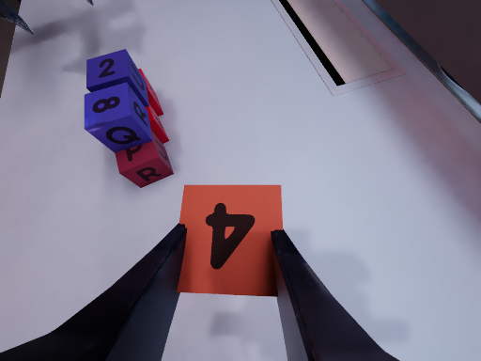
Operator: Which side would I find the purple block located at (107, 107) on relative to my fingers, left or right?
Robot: Left
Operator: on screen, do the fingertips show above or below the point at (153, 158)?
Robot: Below
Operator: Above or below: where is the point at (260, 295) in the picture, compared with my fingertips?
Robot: Below
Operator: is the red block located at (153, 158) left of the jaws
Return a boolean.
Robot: True
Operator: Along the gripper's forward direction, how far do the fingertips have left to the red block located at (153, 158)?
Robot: 5.6 inches
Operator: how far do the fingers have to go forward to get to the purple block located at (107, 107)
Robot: 5.7 inches
